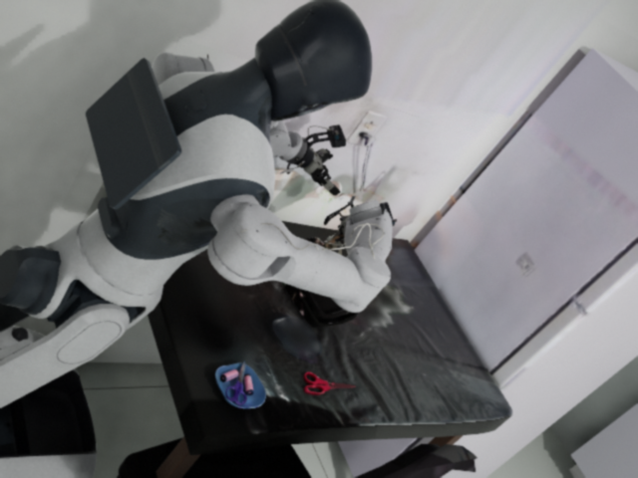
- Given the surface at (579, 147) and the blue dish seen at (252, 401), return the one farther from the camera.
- the surface at (579, 147)
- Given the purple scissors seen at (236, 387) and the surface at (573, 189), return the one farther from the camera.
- the surface at (573, 189)
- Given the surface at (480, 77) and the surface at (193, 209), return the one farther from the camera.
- the surface at (480, 77)
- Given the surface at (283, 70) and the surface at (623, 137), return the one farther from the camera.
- the surface at (623, 137)
